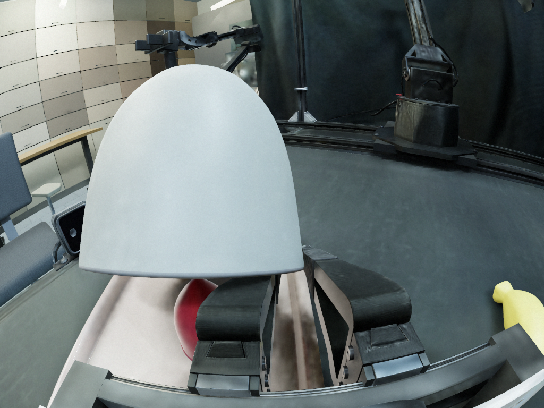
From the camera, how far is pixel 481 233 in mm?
202

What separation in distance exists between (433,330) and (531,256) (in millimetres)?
160

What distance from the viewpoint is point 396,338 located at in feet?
0.197

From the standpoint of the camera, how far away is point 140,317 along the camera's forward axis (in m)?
0.150

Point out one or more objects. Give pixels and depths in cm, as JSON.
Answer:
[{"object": "grey round bin", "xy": [209, 159], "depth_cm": 9.2}]

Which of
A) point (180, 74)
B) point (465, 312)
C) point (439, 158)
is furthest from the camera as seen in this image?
point (439, 158)

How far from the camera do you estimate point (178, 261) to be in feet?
0.258

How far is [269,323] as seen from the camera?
105 mm

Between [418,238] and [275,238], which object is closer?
[275,238]

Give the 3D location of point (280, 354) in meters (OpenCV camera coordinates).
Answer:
(0.005, 0.084, 0.126)

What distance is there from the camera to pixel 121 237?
0.260ft

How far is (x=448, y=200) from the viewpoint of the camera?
268 mm

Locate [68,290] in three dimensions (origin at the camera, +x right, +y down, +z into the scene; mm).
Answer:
(-183, 78, 171)

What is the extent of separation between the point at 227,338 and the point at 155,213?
47 mm

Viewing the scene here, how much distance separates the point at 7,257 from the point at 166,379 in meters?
1.284

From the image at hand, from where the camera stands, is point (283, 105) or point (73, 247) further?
point (283, 105)

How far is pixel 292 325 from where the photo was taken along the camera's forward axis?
0.143m

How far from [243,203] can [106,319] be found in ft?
0.475
